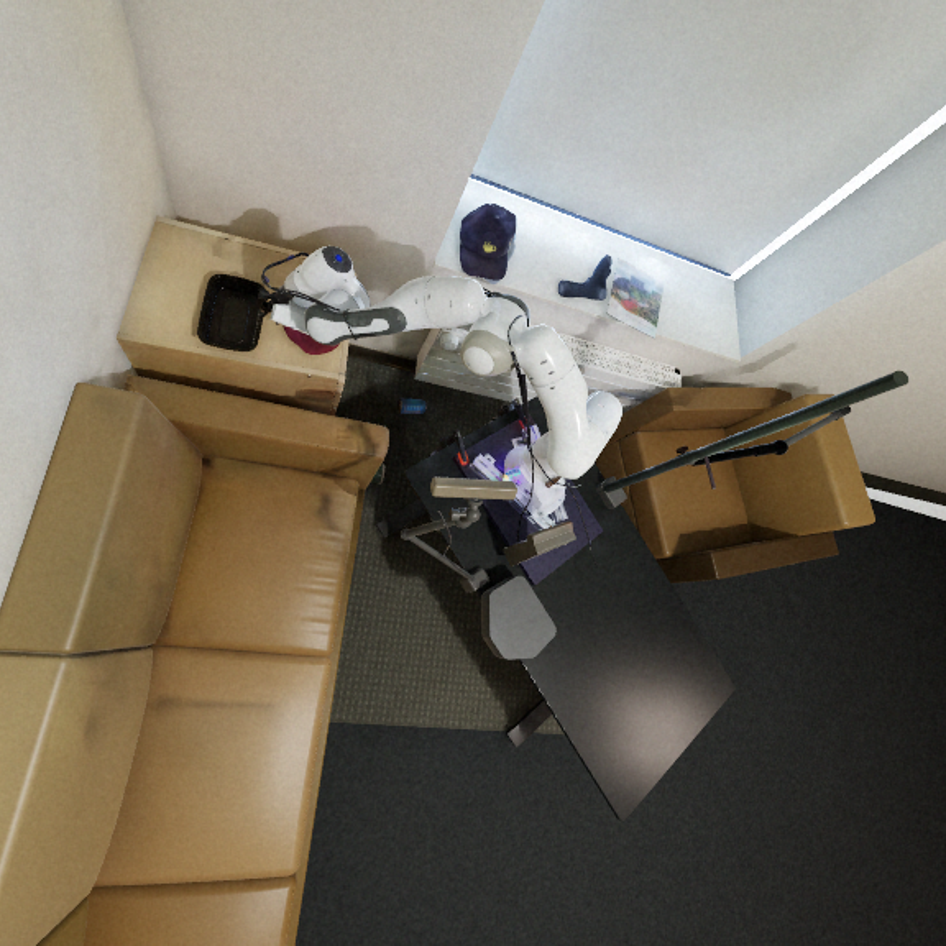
For the log: distance between the printed magazine at pixel (628, 307) and the dark blue cap at pixel (485, 245), in centimeters? No need to be exact.
62 cm

What's the biggest dimension of the dark blue cap at pixel (485, 245), in centimeters? No need to be exact.
25 cm

How wide does the dark blue cap at pixel (485, 245) measure, in centimeters? No need to be exact.
17 cm

